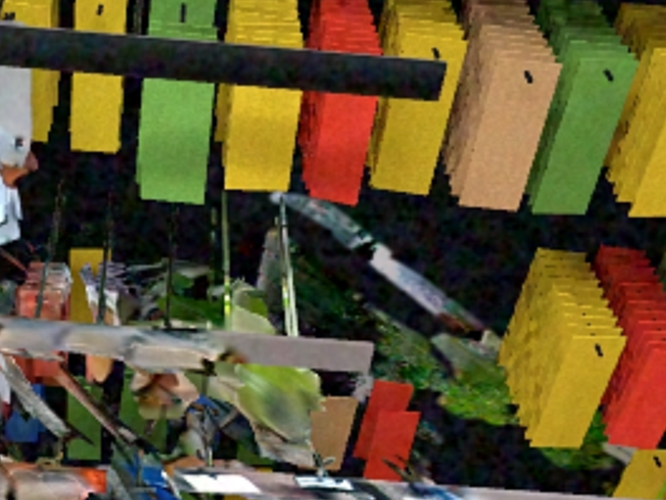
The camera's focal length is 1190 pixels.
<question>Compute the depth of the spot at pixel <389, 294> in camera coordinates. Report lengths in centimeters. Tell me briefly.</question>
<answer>It's roughly 166 centimeters from the lens.</answer>
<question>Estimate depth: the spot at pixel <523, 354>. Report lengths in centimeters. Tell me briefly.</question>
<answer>Somewhere near 159 centimeters.</answer>
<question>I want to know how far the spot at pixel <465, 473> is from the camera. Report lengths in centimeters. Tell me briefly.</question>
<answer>189 centimeters from the camera.</answer>
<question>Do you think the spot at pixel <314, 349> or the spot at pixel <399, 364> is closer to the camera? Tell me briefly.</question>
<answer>Closer: the spot at pixel <314, 349></answer>
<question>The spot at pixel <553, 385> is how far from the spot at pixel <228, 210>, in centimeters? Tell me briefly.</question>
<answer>It comes to 46 centimeters.</answer>
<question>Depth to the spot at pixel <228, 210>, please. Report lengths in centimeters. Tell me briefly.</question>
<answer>The camera is 155 centimeters from the spot at pixel <228, 210>.</answer>
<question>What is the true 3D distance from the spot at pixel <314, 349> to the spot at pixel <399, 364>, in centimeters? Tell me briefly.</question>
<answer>Roughly 46 centimeters in a straight line.</answer>
